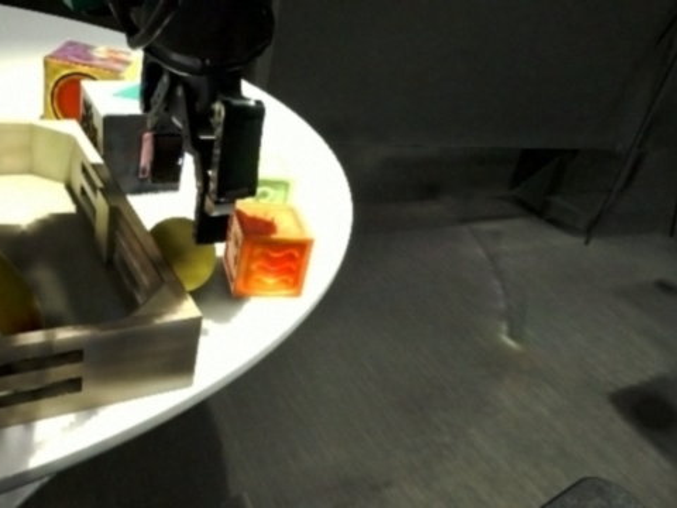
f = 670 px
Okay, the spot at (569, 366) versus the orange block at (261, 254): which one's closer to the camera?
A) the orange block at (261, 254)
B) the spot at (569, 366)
A)
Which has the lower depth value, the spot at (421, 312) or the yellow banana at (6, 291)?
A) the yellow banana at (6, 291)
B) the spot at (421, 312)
A)
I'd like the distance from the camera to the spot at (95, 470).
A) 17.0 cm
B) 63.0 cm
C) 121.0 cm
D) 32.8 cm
C)
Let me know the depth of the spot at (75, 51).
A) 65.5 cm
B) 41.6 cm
A)
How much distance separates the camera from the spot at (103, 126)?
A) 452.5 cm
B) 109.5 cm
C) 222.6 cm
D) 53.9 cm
D)
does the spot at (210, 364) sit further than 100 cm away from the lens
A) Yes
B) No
B)
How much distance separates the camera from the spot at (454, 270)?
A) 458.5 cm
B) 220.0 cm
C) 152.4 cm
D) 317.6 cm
B)
